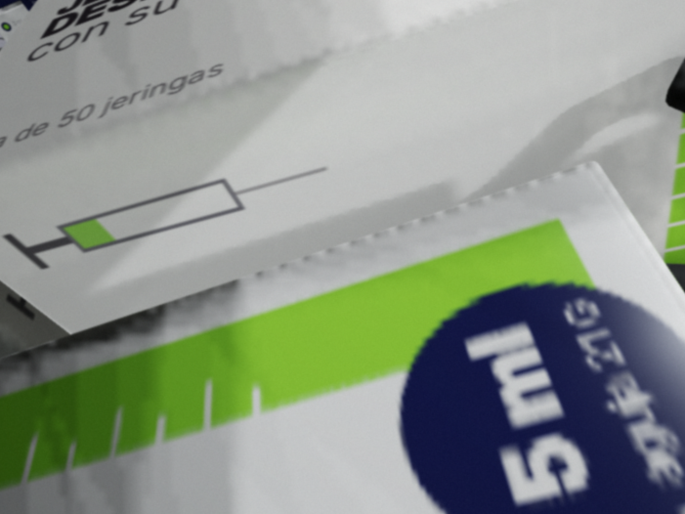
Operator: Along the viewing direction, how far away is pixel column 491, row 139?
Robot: That's 0.131 metres.
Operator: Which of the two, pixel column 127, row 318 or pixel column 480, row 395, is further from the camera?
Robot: It's pixel column 127, row 318.
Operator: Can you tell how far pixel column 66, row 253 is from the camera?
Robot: Maybe 0.159 metres.
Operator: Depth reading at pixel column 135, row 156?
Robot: Roughly 0.135 metres from the viewpoint.
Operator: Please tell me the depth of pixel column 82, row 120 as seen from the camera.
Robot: Its depth is about 0.135 metres.
